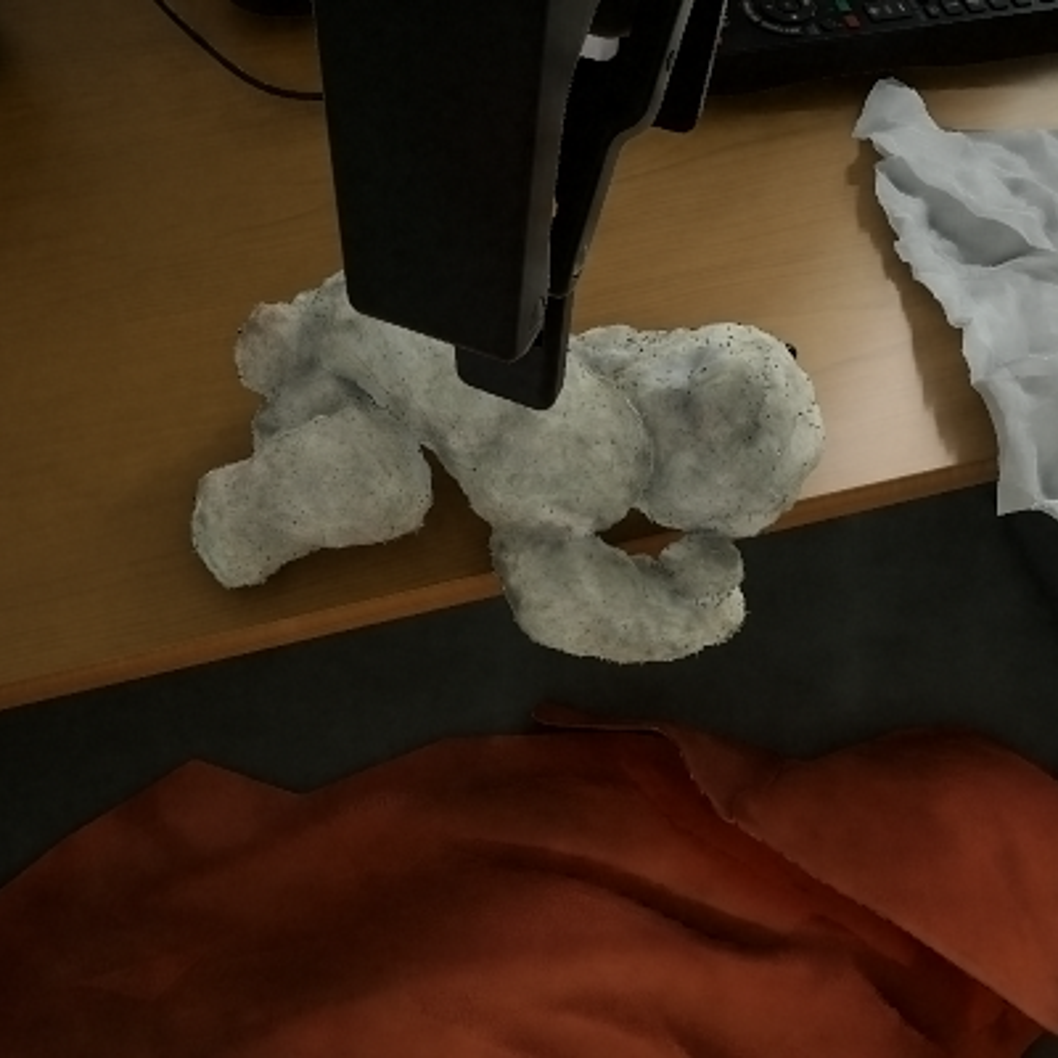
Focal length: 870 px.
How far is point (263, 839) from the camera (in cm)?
45.5
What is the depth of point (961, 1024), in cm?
39.3
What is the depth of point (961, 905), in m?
0.381
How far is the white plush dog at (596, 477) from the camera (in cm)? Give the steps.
Physical span ≈ 15.9 cm
Endpoints: (257, 411), (780, 514)
Span in the image = √((780 − 257)² + (514 − 411)²) = 533 px
Distance = focal length × physical span / span in the image = 870 × 15.9 / 533 = 26.0 cm
